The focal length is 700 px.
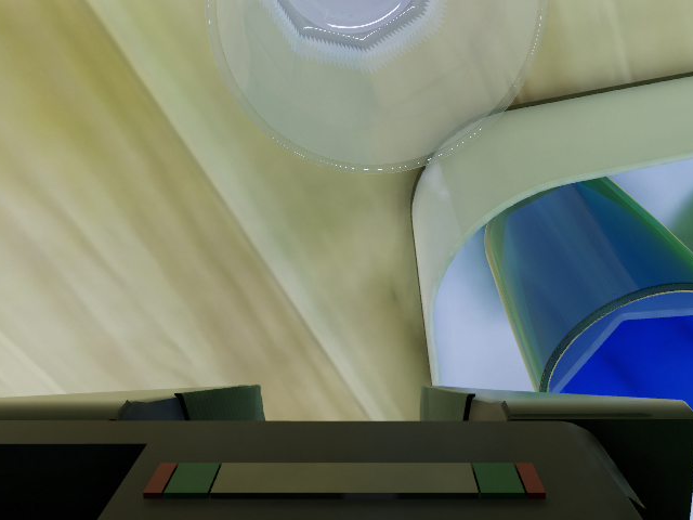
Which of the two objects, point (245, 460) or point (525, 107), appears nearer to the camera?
point (245, 460)

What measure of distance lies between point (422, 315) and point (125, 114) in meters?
0.160

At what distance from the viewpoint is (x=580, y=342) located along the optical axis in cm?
21.5

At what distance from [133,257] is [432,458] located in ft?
0.863

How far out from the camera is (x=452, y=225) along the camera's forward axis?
233 mm

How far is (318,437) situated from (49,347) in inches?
11.60

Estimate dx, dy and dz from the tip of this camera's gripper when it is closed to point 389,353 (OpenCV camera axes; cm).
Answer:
(2.2, 1.3, 19.7)

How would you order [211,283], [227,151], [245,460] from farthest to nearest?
1. [211,283]
2. [227,151]
3. [245,460]

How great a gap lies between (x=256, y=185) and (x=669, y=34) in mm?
176

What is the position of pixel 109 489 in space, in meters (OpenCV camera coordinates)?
(-0.023, 0.022, 0.068)

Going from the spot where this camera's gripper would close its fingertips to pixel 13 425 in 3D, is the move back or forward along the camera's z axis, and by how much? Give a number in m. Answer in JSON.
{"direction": "back", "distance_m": 0.080}

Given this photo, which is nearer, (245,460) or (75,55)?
(245,460)

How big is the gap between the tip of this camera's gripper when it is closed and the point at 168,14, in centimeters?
17.1

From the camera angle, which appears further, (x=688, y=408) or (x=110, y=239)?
(x=110, y=239)

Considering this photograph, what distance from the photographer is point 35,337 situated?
325mm

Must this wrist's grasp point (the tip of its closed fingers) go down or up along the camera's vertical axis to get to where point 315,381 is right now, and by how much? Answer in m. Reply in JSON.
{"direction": "down", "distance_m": 0.028}

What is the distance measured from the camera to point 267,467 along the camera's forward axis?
6.1cm

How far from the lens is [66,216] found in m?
0.293

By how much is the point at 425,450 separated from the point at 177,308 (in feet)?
0.890

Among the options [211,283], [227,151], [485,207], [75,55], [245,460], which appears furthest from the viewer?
[211,283]

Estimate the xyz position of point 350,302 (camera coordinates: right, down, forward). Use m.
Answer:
(0.002, 0.020, 0.329)

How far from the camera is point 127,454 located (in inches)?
2.66

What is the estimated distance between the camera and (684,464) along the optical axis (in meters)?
0.072

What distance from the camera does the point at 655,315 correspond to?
20.5 centimetres

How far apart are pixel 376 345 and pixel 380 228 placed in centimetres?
6.7

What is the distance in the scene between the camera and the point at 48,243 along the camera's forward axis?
0.299 m

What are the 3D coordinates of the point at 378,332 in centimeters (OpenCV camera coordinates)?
(1.6, 3.5, 34.0)
